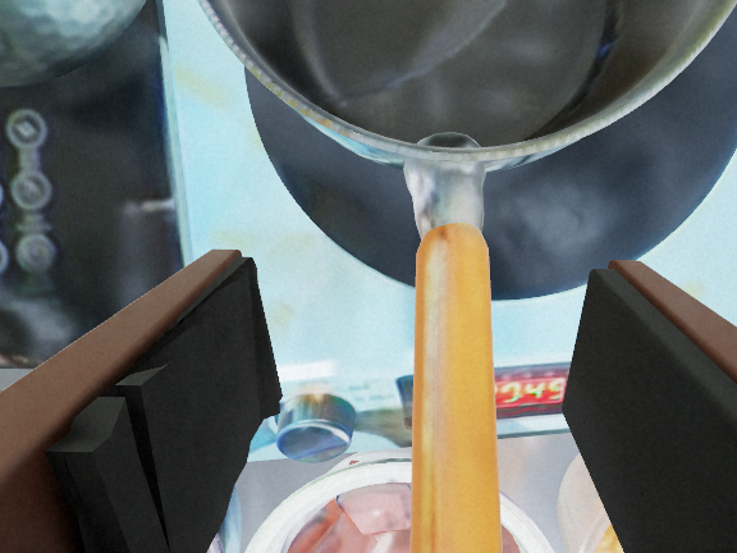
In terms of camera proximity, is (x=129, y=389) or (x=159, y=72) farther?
(x=159, y=72)

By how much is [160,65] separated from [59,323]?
143 mm

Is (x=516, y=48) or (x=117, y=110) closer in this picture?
(x=516, y=48)

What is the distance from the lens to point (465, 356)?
0.124 meters

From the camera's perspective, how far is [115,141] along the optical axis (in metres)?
0.235

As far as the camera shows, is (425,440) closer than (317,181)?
Yes

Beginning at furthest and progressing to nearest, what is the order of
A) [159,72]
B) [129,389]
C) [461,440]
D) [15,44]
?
[159,72] → [15,44] → [461,440] → [129,389]

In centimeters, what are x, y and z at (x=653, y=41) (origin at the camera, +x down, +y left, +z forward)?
(-9.2, -11.1, 16.3)

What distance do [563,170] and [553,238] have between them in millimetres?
33

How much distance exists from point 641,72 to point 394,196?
113mm

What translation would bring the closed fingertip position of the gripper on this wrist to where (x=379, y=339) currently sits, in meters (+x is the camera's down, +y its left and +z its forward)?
(0.022, 0.002, 0.155)

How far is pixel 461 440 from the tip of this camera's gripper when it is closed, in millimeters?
65

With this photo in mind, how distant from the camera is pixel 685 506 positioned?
3.7 centimetres

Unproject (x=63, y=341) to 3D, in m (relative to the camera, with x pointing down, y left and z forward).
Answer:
(0.034, 0.158, 0.242)

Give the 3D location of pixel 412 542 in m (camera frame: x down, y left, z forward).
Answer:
(0.073, -0.012, 0.120)

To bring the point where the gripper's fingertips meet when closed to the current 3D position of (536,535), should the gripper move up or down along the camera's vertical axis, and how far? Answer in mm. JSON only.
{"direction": "down", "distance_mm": 117}

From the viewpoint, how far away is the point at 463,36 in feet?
0.680

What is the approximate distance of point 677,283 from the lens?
205 mm

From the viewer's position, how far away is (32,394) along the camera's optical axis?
3.5 cm

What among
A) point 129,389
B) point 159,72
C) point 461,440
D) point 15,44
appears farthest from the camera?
point 159,72

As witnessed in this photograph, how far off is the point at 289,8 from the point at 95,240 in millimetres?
151

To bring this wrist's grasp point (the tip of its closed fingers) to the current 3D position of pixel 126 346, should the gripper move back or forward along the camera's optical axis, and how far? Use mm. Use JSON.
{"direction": "back", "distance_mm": 25}

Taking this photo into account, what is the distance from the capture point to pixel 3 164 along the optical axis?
0.242 meters

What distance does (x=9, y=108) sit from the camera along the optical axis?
240 mm

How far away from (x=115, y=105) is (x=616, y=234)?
10.22 inches

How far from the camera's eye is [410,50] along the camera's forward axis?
210 millimetres

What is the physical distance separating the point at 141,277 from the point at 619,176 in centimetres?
24.6
